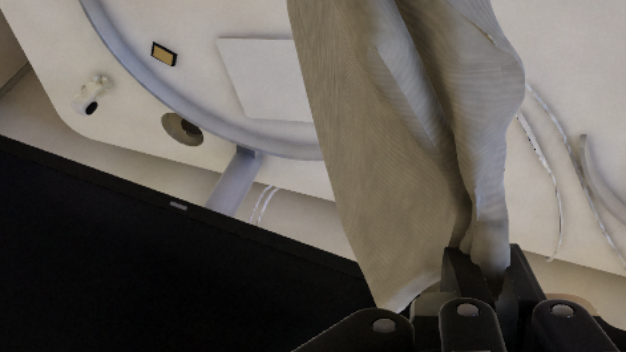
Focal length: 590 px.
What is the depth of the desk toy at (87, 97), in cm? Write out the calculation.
Real size: about 6.4 cm
Edges: (76, 114), (103, 77)
Size in pixels = sqrt((103 - 76)^2 + (114 - 77)^2) = 46 px
Depth = focal length * real size / size in pixels = 590 * 6.4 / 46 = 82.1 cm
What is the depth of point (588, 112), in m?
0.619
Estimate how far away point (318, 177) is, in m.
0.840
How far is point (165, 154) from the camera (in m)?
0.907
